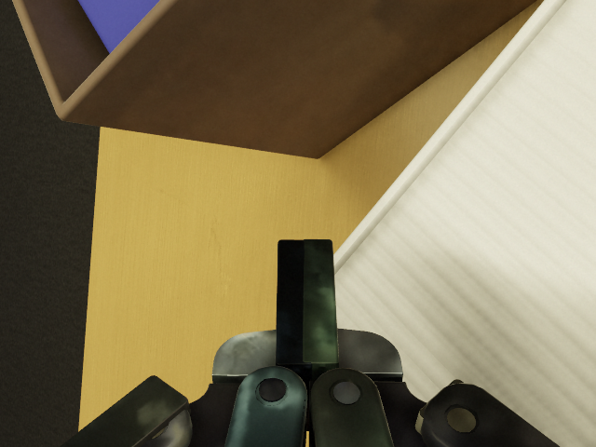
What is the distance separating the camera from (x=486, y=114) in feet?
0.555

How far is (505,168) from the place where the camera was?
16.7 cm

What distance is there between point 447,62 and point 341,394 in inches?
15.90

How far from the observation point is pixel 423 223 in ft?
0.589

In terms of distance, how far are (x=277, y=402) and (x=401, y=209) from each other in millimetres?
100

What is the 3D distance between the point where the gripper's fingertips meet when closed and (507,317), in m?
0.068

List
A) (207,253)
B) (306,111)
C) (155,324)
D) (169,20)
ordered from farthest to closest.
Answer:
(155,324)
(207,253)
(306,111)
(169,20)

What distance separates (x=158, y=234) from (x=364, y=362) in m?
0.542

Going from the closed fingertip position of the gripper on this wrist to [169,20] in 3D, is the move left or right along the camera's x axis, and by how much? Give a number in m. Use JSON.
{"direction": "left", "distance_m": 0.061}

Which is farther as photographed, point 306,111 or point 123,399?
point 306,111

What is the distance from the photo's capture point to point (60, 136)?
1856mm

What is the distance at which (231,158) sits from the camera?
57.4 centimetres

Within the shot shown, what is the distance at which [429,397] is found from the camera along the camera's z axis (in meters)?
0.182

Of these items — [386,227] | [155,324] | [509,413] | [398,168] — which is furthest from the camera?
[155,324]

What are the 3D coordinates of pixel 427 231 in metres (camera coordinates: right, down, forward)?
(0.040, 0.002, 0.179)

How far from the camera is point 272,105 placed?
388 millimetres

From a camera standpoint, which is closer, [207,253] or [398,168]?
[398,168]

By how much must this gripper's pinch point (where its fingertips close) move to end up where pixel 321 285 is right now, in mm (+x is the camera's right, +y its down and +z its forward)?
(3, 1, -20)

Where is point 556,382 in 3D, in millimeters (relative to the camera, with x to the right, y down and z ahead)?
(73, 45, 164)

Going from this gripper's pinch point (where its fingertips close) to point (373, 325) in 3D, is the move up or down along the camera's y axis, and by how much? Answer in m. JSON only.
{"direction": "down", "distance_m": 0.022}

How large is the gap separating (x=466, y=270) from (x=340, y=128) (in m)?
0.316

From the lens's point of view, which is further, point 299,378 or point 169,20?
point 169,20

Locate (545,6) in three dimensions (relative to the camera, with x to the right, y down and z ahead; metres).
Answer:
(0.066, -0.058, 0.155)

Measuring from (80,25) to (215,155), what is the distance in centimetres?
25.0

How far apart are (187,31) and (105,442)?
23.0 centimetres

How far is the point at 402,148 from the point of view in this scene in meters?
0.481

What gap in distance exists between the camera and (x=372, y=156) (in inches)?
19.49
